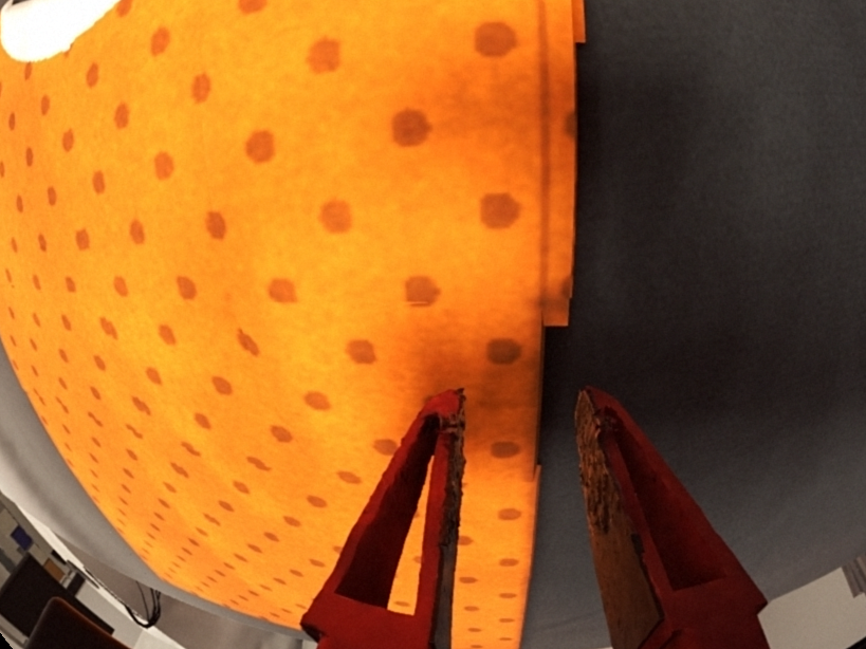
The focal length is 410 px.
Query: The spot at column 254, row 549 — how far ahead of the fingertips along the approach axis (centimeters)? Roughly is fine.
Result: Something like 1 centimeter.
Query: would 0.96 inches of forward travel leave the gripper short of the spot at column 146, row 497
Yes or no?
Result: No.
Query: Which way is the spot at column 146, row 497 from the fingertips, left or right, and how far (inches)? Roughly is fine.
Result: My estimate is 8 inches to the left.
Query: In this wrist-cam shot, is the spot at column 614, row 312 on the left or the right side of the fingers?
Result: Right for the spot at column 614, row 312.
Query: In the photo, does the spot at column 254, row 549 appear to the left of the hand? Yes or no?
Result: Yes.
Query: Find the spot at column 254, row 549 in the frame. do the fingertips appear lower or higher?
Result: In the frame, the fingertips appear higher than the spot at column 254, row 549.
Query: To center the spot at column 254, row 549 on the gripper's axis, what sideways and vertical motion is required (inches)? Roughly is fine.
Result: It's 5 inches to the left and 5 inches down in the gripper's frame.
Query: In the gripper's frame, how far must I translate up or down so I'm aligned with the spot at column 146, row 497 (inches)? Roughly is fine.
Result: It's 4 inches down in the gripper's frame.
